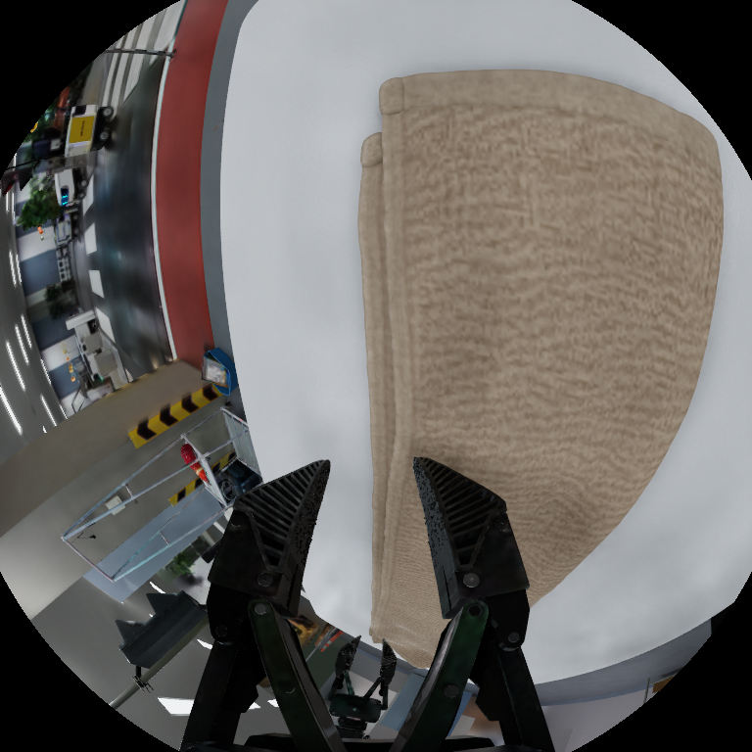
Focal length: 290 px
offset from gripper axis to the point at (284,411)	7.2 cm to the left, 3.1 cm down
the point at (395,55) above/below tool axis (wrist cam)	20.1 cm up
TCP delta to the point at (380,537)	0.6 cm to the right, 13.6 cm down, 3.3 cm forward
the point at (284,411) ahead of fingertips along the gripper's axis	8.0 cm
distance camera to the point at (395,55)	7.9 cm
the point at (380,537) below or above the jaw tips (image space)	below
